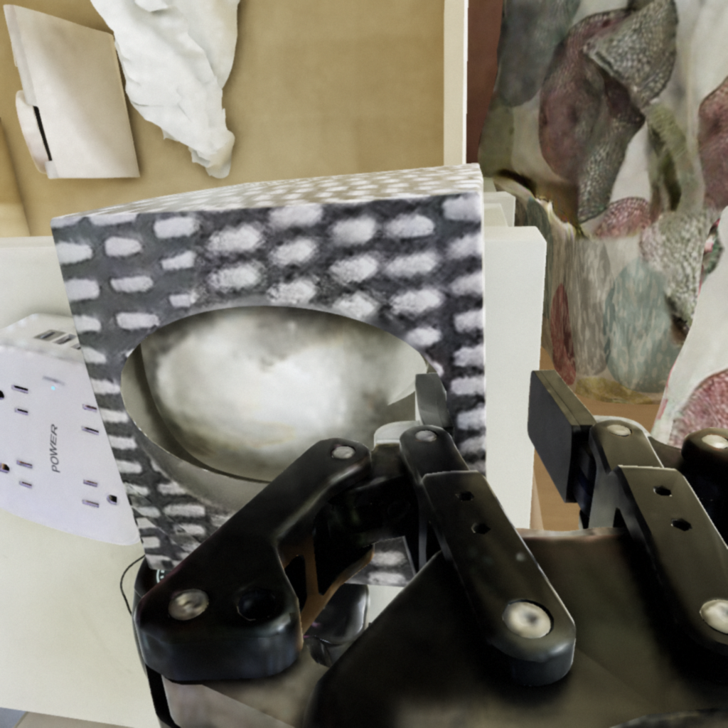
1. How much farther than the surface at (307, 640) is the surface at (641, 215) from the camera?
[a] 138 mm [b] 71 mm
a
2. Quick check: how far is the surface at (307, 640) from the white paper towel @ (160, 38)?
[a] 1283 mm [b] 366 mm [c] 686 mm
b
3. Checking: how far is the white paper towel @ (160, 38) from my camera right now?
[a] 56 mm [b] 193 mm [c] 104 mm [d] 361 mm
d
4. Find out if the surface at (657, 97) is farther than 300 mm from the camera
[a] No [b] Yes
b
